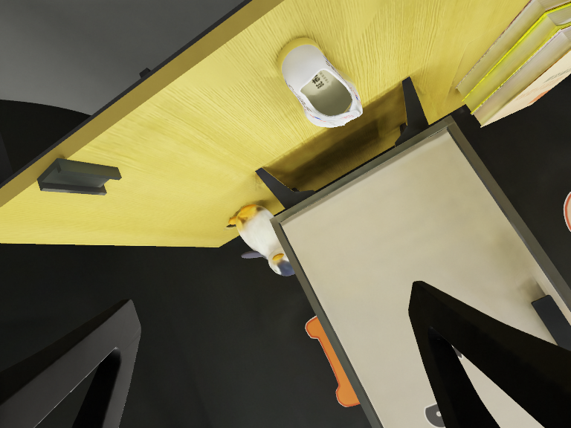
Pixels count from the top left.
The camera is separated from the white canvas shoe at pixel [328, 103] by 612 millimeters.
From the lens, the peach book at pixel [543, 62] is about 668 millimeters away.
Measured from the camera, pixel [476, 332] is 78 millimeters away.
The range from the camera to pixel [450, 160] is 642 millimeters.
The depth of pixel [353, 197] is 684 millimeters.
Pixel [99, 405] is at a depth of 94 millimeters.
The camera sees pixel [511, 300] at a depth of 588 millimeters.
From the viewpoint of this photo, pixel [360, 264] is 667 millimeters away.
